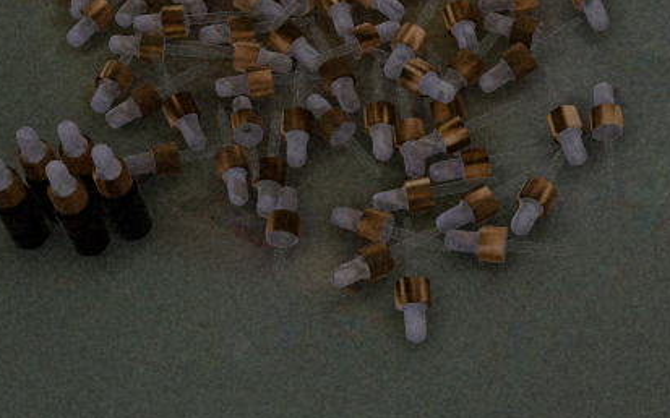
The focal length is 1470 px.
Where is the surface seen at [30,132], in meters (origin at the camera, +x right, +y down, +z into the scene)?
(-0.169, -0.043, 0.817)

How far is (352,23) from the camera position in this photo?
0.919 metres

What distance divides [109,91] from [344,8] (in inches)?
6.08

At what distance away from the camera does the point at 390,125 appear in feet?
2.855

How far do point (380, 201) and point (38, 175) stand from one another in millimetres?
195

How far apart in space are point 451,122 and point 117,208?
7.74 inches

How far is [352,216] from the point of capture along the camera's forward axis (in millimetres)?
839

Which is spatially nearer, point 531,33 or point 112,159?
point 112,159

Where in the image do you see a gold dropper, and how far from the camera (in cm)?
(244, 132), 87.9 cm

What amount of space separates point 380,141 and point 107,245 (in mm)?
171

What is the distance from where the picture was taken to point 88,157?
83.0cm

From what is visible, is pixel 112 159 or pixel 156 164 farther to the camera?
pixel 156 164

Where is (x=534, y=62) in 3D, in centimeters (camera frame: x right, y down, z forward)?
(11.9, -8.7, 88.1)

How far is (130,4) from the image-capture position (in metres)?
0.944

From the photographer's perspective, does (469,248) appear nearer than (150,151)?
Yes

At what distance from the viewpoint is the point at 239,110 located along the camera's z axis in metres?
0.882

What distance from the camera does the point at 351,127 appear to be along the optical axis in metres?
0.882

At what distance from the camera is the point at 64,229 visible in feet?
2.757
